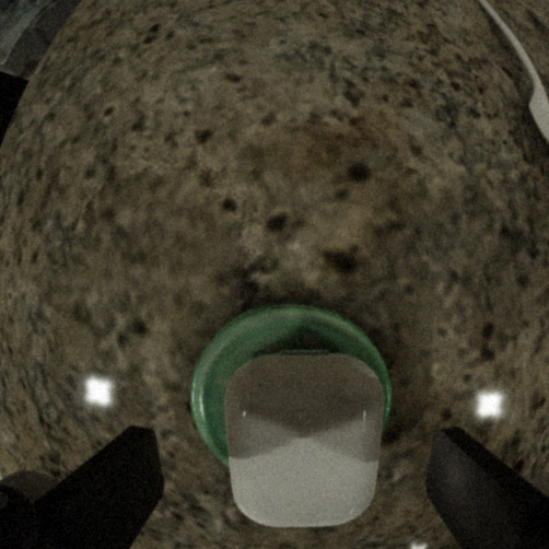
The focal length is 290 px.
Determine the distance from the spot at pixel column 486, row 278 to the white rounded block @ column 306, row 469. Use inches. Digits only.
4.0
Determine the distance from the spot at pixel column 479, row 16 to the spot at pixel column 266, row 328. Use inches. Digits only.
9.8
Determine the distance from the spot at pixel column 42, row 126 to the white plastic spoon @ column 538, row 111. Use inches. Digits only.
11.9
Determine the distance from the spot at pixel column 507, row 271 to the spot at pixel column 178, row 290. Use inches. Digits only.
5.6
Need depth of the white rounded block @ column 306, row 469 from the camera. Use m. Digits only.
0.064
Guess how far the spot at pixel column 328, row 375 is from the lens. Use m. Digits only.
0.067
